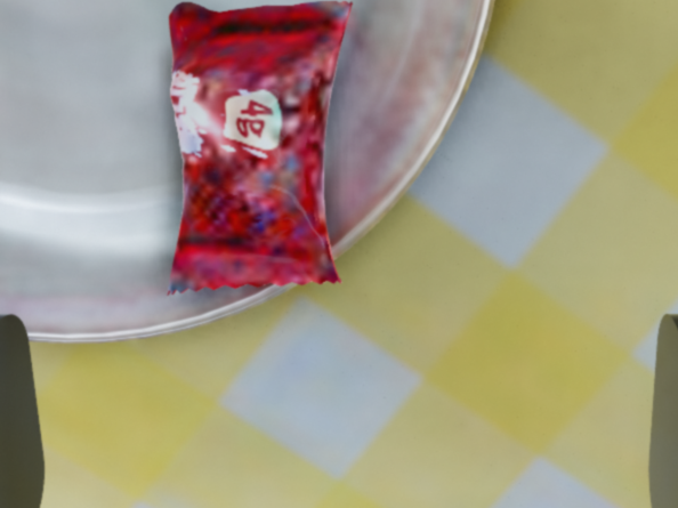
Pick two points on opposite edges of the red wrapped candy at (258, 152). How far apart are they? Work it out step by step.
Physical size ~ 4.5 cm
Edges: (258, 287), (260, 5)
Apparent size = sqrt((260 - 258)**2 + (287 - 5)**2) = 282 px
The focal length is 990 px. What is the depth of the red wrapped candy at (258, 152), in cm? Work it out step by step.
Distance from the camera = focal length * physical size / apparent size = 990 * 4.5 / 282 = 15.8 cm
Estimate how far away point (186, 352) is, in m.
0.182
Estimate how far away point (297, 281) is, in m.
0.155
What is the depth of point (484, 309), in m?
0.178
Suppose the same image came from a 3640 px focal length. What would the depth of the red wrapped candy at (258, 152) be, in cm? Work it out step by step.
Distance from the camera = focal length * physical size / apparent size = 3640 * 4.5 / 282 = 58.1 cm
